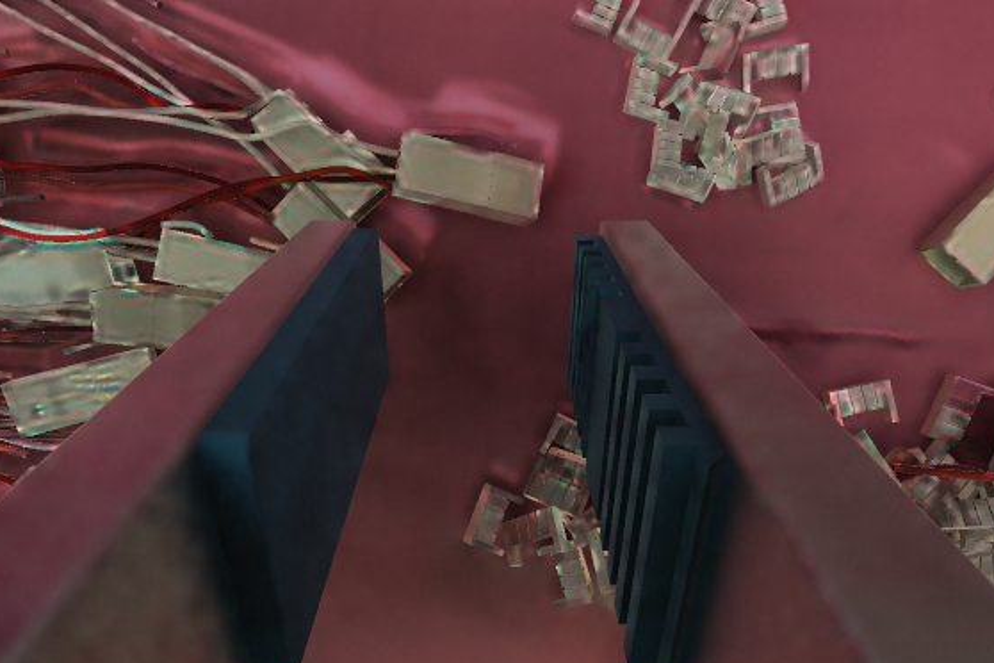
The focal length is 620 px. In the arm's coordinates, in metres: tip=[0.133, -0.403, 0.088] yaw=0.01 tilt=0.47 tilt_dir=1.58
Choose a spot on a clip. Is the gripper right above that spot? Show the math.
Clip: at (848, 396)
Spot straight below the gripper: (482, 324)
Gap right in the image ≈ 0.070 m
Gap up in the image ≈ -0.015 m
Image right, in the arm's axes = (cos(yaw), sin(yaw)) = (cos(0.01), sin(0.01)) = (1.000, 0.010)
Image up, in the arm's axes = (-sin(yaw), cos(yaw)) = (-0.010, 1.000)
Move = gap right × image right + gap up × image up = 0.070 × (1.000, 0.010) + (-0.015) × (-0.010, 1.000) = (0.070, -0.014) m
Goal = tip + move = (0.133, -0.403) + (0.070, -0.014) = (0.203, -0.417) m
Length of the move = √(0.070² + (-0.014)²) = 0.071 m
Lined up (within 0.02 m)? 0.071 ≥ 0.02, so no
